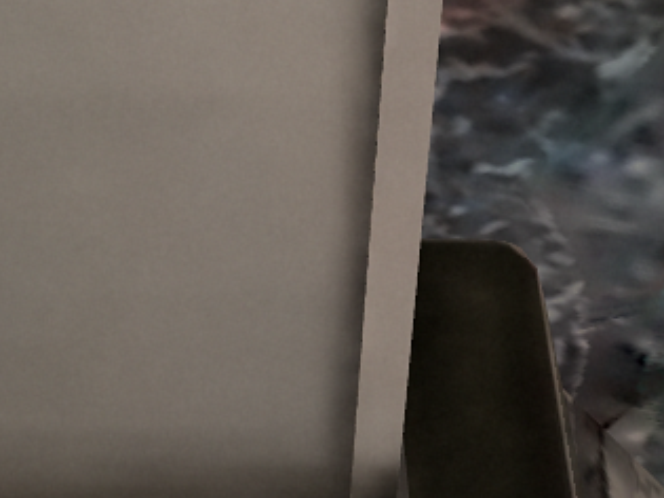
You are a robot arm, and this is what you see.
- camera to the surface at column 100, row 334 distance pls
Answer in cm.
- Around 7.0 cm.
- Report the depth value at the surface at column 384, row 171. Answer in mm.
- Around 67 mm.
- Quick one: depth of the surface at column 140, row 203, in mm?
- Roughly 67 mm from the viewpoint.
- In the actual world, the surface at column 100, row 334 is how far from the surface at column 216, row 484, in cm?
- Close to 0.9 cm.
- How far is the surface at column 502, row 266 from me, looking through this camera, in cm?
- It's about 8.4 cm away.
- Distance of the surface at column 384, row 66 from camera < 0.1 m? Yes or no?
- yes
